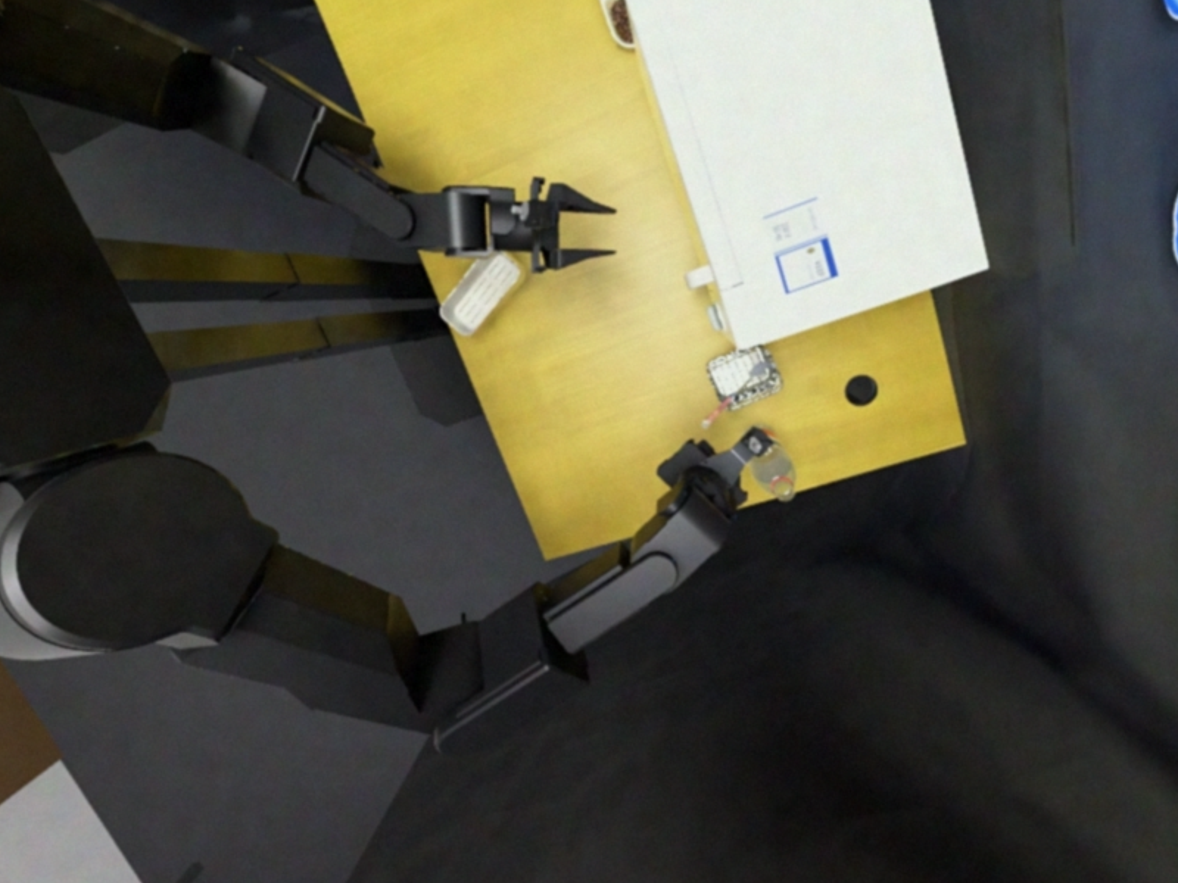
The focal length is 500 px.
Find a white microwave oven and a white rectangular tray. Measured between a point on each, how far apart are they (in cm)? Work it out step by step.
White microwave oven: at (840, 12), depth: about 53.8 cm
White rectangular tray: at (491, 280), depth: about 87.1 cm
Gap across the image: about 51.1 cm
Depth gap = 87.1 - 53.8 = 33.3 cm
Total distance = sqrt(gap across the image^2 + depth gap^2) = sqrt(51.1^2 + 33.3^2) = 61.0 cm
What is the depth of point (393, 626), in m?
0.476
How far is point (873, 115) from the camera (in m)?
0.556
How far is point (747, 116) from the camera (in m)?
0.567
